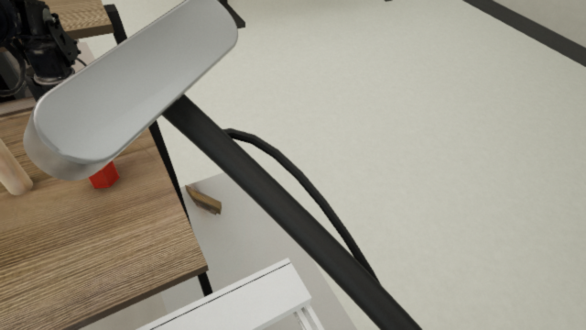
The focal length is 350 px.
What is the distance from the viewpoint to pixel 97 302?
0.40m

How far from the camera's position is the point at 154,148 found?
1.879ft

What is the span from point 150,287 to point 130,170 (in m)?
0.20

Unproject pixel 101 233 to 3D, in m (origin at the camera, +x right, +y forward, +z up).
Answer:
(-0.253, 0.463, -0.090)

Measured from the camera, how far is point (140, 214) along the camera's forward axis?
486 millimetres

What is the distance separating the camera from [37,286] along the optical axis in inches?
16.17

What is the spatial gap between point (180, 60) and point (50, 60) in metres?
0.34

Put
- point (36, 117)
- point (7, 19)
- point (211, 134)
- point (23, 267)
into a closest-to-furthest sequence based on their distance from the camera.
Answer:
point (36, 117)
point (211, 134)
point (7, 19)
point (23, 267)

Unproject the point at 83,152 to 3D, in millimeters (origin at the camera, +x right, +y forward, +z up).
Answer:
(-60, 100, 4)

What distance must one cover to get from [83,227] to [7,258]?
8.6cm

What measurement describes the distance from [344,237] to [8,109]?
27.35 inches

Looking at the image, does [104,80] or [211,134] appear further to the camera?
[211,134]

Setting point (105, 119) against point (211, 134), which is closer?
point (105, 119)

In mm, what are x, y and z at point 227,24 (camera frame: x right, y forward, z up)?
(-27, 146, 58)

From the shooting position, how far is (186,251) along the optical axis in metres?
0.46

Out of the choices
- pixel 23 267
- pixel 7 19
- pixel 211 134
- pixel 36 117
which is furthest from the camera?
pixel 23 267

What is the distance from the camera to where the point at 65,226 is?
465mm

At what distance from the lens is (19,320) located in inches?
15.16

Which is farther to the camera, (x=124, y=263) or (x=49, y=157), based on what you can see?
(x=124, y=263)

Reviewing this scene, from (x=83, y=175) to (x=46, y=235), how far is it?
0.43 metres

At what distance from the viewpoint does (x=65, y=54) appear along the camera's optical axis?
0.38 m

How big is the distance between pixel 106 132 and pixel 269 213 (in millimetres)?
63

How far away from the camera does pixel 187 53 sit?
13.0cm
